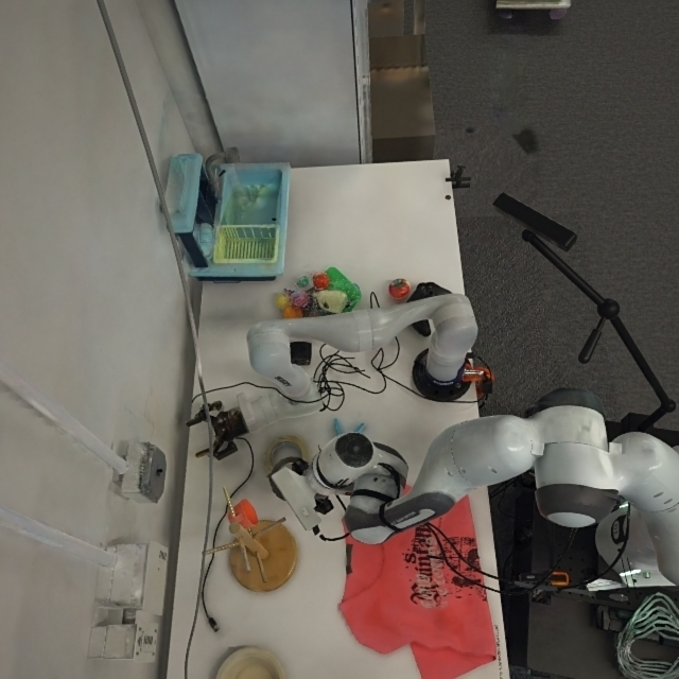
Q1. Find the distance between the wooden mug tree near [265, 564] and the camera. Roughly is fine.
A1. 1.5 meters

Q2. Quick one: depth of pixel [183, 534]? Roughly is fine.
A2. 1.6 meters

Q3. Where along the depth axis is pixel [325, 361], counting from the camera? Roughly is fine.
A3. 1.8 meters

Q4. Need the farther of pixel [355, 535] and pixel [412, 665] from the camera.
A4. pixel [412, 665]

